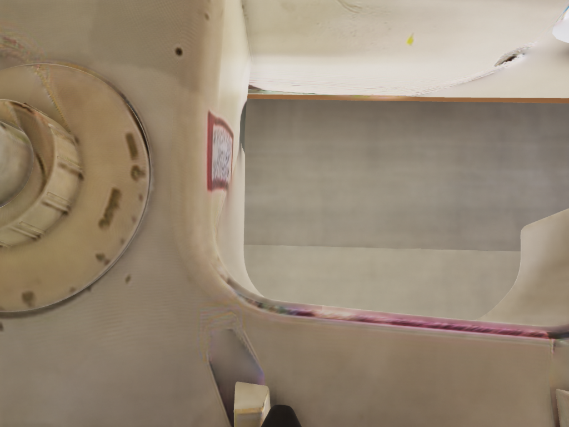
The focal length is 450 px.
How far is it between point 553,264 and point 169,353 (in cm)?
15.5

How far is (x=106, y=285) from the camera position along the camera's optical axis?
0.13m

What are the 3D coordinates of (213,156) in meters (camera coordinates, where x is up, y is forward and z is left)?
(0.019, 0.149, 0.024)

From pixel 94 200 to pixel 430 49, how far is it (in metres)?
0.18

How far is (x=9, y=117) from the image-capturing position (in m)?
0.12

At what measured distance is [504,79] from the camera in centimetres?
25.6

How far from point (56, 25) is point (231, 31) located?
6.1 centimetres

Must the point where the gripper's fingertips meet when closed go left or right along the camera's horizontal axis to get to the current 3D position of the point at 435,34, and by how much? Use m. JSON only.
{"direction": "right", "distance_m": 0.073}

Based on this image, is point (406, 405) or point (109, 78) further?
point (109, 78)

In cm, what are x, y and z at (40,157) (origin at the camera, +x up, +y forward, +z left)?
(1.5, 12.0, 6.5)

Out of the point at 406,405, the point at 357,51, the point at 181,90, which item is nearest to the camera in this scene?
the point at 406,405

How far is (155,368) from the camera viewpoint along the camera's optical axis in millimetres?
124

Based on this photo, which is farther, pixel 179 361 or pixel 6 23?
pixel 6 23

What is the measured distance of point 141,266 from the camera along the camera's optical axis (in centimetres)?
13.1

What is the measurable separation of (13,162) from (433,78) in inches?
8.63

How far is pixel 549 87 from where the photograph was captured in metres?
0.26

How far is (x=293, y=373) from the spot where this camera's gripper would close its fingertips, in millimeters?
18

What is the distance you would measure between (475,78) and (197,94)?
0.18 meters

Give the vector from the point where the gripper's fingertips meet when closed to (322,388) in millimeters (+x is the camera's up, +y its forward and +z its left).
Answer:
(3, 16, -11)

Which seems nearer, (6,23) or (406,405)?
(406,405)

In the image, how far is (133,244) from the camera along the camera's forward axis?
5.20 inches

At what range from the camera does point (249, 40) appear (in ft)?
0.74

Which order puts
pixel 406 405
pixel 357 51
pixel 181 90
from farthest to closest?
pixel 357 51, pixel 181 90, pixel 406 405

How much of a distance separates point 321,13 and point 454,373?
15.9 centimetres

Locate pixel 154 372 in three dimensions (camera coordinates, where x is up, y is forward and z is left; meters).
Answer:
(-0.044, 0.124, 0.036)

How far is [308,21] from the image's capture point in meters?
0.21
